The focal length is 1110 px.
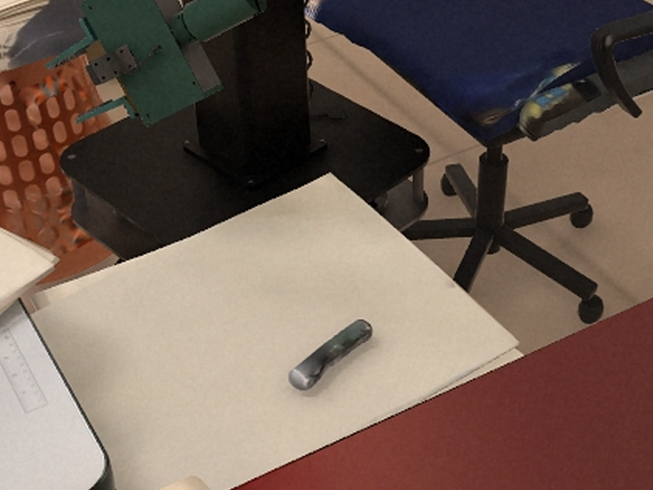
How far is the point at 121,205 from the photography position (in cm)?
177.0

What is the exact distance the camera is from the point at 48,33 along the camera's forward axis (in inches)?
77.01

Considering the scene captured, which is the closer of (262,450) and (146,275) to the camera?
(262,450)

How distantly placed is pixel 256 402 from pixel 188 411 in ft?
0.23

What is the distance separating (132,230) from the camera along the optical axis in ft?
6.20

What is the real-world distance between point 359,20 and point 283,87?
0.588 feet

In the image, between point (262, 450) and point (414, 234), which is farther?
point (414, 234)

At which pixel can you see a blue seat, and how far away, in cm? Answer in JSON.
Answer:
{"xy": [535, 17], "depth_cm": 176.2}

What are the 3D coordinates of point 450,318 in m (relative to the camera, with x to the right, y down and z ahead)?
(0.139, 0.083, 1.243)

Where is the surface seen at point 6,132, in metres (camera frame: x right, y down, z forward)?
(-0.569, -0.201, 2.044)

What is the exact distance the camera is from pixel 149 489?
1081 millimetres

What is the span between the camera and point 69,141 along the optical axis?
6.949 feet

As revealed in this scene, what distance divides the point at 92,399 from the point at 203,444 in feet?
0.45

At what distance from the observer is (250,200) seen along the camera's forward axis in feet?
5.81

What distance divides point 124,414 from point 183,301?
0.17 m

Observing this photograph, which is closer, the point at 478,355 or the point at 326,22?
the point at 478,355

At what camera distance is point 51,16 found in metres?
1.95

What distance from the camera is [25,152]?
6.810ft
